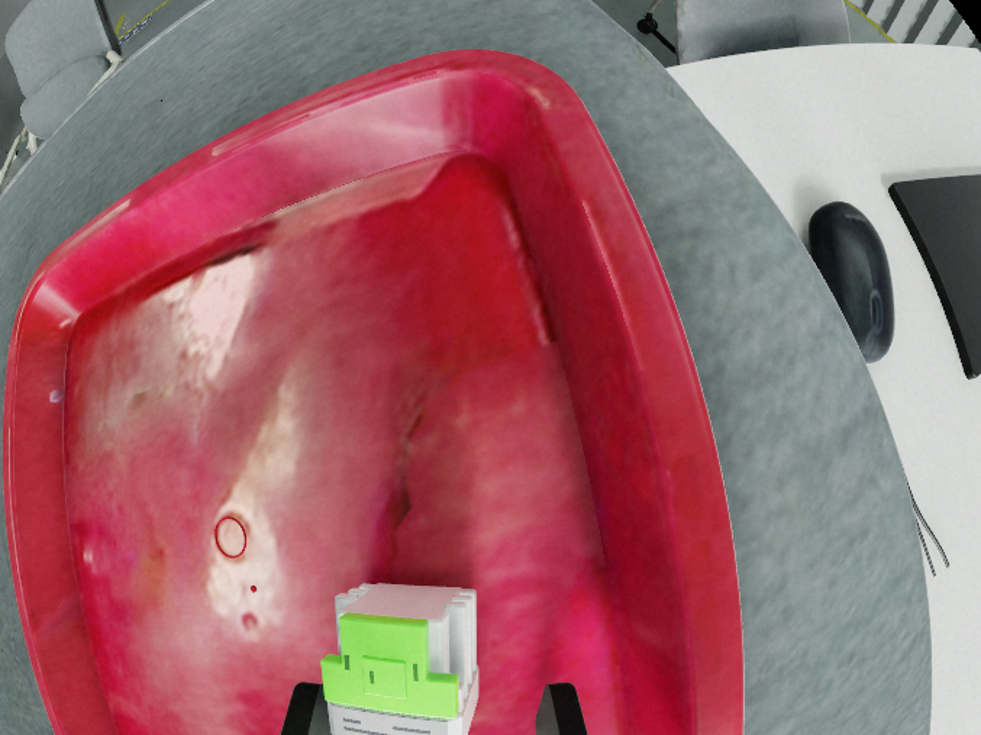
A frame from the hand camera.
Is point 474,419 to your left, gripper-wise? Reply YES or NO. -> NO
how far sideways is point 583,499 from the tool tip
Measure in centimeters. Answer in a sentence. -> The off-center distance of point 583,499 from the gripper centerline is 3.7 centimeters right.
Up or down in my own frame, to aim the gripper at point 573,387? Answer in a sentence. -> In the gripper's frame, the vertical direction toward point 573,387 is up.
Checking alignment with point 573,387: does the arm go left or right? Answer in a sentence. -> Measured against the claw, point 573,387 lies right.
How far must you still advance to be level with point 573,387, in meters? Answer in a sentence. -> The axial distance from the jaws to point 573,387 is 0.040 meters.
